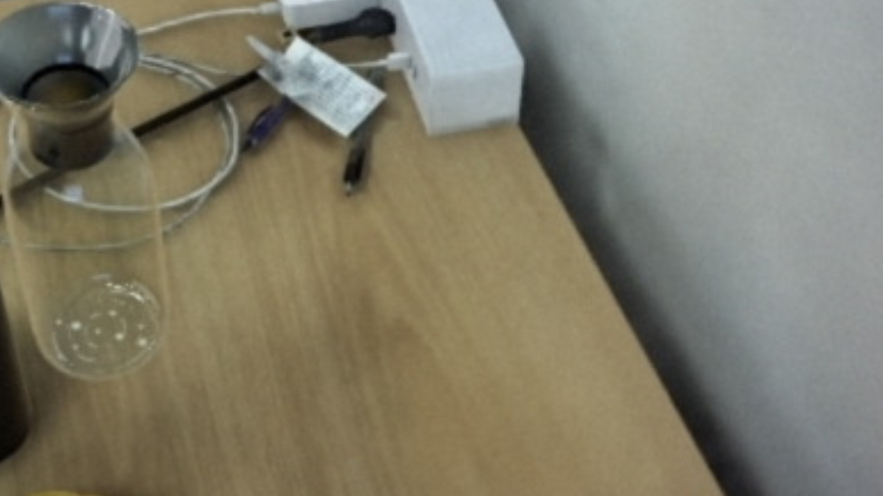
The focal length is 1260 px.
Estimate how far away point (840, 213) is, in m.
0.79
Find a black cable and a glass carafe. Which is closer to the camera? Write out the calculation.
Black cable: at (168, 115), depth ≈ 96.7 cm
Glass carafe: at (81, 307), depth ≈ 75.0 cm
Depths: 75.0 < 96.7
Answer: glass carafe
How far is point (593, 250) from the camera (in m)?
1.16
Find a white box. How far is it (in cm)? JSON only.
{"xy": [444, 35], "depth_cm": 97.9}
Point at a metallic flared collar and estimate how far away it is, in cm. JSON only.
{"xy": [56, 40], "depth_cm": 68.9}
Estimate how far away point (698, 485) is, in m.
0.79
